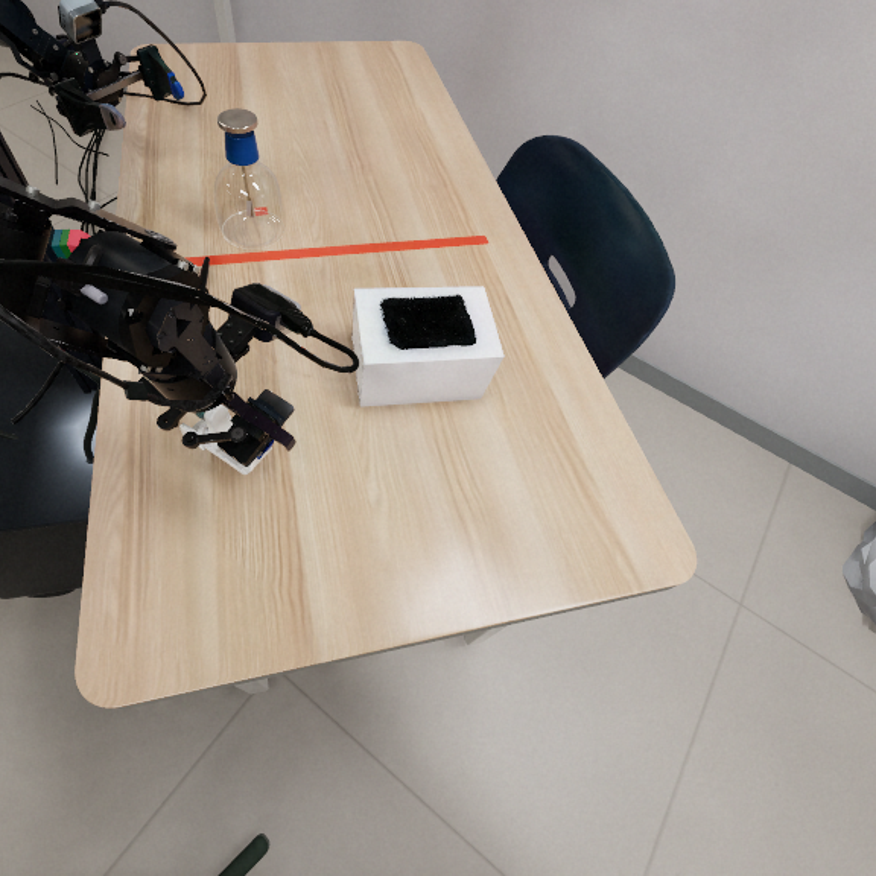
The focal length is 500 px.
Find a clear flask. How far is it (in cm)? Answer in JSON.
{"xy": [256, 190], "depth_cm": 64.1}
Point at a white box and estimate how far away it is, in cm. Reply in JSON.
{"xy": [428, 373], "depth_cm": 54.2}
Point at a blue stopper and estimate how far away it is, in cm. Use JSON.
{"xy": [239, 137], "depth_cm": 59.9}
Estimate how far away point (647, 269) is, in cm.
66.4
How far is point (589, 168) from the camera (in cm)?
76.1
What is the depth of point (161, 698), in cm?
42.3
